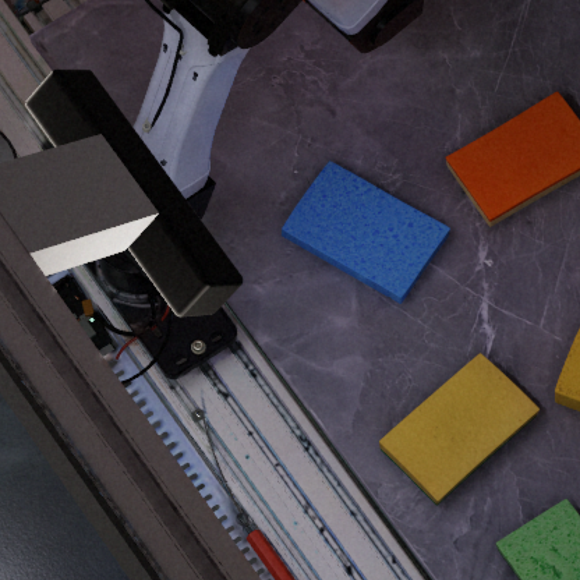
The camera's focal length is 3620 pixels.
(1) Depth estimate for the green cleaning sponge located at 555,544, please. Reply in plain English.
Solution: 2.90 m or so.
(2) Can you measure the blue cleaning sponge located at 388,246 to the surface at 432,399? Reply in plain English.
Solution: Straight line: 0.14 m.
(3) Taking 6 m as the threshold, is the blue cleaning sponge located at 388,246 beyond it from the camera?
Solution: nope
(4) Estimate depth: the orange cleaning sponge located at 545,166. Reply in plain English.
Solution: I'd say 3.03 m.
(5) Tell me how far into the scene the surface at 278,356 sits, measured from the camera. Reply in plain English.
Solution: Looks like 3.00 m.
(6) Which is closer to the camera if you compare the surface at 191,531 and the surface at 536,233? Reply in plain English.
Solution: That would be the surface at 191,531.
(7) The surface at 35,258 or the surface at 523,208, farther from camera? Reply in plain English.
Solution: It would be the surface at 523,208.
